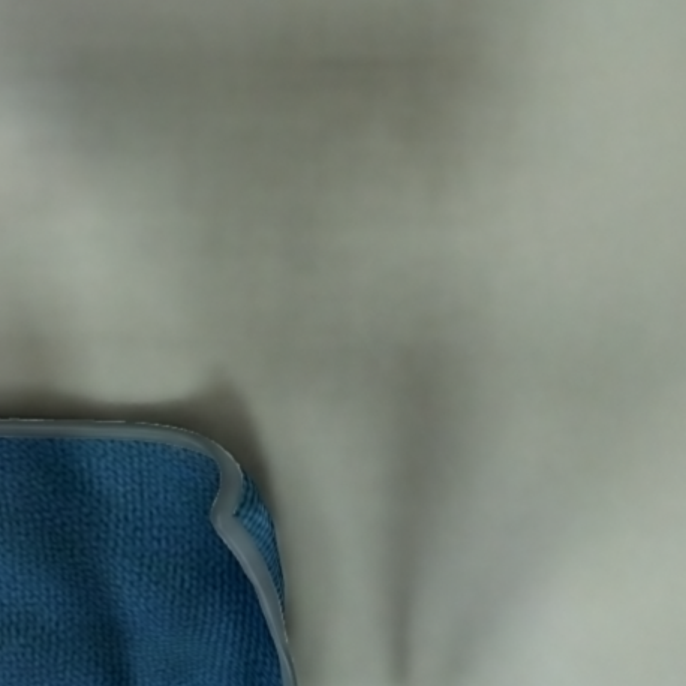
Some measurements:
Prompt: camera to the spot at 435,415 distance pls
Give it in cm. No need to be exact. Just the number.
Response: 13

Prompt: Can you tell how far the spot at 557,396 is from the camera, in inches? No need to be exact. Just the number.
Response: 5

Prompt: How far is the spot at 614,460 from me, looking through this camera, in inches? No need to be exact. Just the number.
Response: 5

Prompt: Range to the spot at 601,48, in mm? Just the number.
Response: 115

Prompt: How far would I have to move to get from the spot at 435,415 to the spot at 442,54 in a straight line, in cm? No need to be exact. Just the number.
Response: 7

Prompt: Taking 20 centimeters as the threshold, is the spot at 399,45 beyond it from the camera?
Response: no

